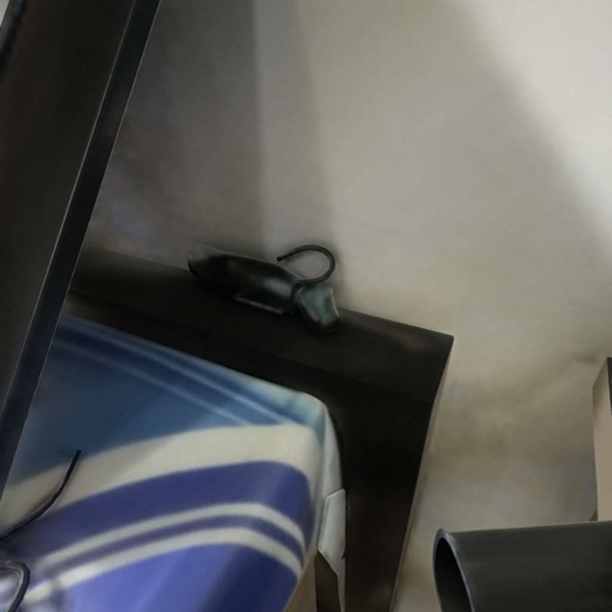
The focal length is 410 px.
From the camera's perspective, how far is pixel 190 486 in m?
0.24

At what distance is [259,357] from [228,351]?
0.109ft

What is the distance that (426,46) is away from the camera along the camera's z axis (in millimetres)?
270

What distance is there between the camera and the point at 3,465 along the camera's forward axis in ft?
0.70

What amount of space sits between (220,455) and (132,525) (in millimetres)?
61

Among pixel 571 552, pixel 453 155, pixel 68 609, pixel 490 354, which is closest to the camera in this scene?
pixel 571 552

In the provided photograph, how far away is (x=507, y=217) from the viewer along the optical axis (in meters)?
0.30

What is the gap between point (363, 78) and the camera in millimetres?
297

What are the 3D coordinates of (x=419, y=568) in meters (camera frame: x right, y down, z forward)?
(0.158, 0.367, 0.576)

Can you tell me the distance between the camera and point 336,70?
0.30 meters

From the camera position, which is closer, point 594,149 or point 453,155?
point 594,149

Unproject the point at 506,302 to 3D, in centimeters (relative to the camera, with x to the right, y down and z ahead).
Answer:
(16.1, -0.3, 33.0)

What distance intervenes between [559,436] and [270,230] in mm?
326

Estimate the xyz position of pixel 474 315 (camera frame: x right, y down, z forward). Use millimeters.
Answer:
(143, 8, 349)

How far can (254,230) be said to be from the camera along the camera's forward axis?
0.41 m

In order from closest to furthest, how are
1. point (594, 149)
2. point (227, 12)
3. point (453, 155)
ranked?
point (594, 149)
point (453, 155)
point (227, 12)

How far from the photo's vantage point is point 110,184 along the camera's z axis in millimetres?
474

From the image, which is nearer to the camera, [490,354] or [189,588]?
[189,588]

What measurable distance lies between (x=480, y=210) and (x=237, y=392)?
0.23 m

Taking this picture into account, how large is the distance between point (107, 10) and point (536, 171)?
27.5 cm

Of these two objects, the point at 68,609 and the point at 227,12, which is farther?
the point at 227,12

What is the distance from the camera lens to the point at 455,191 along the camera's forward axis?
1.006 ft

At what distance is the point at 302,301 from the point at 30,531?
0.24 metres
